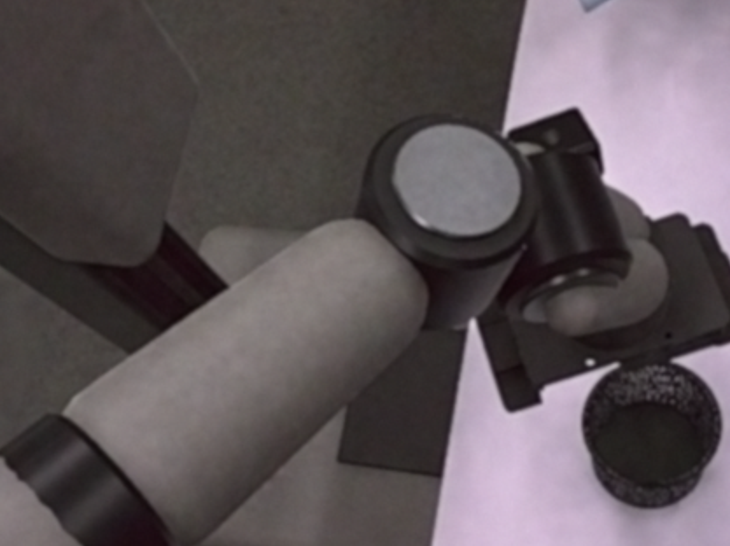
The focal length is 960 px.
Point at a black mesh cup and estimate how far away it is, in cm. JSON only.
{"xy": [667, 455], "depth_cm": 73.0}
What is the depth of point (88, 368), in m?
1.619
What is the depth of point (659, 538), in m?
0.716
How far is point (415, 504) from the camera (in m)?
1.214
